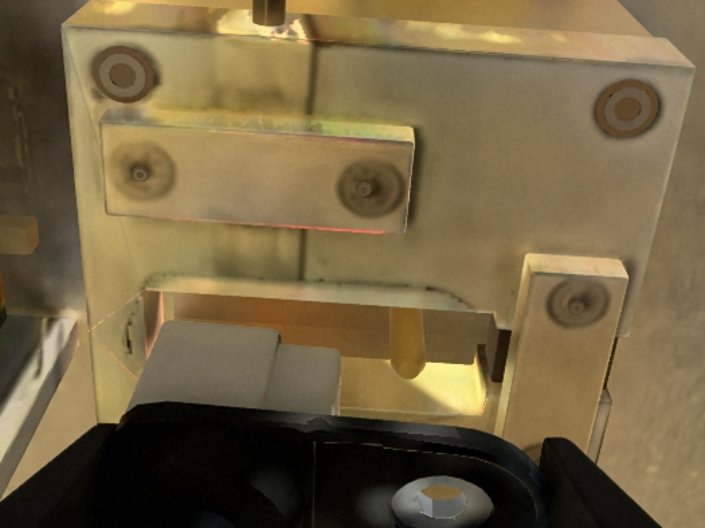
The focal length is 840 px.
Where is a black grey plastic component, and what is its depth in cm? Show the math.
Location: (199, 484)
Edge pixels: (114, 454), (527, 454)
Size in pixels = 527 − 114 = 413 px
Actual size ≈ 4.8 cm
Depth = focal length × actual size / size in pixels = 840 × 4.8 / 413 = 9.8 cm
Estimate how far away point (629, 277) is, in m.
0.119
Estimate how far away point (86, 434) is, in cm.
9.8
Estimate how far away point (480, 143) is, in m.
0.110
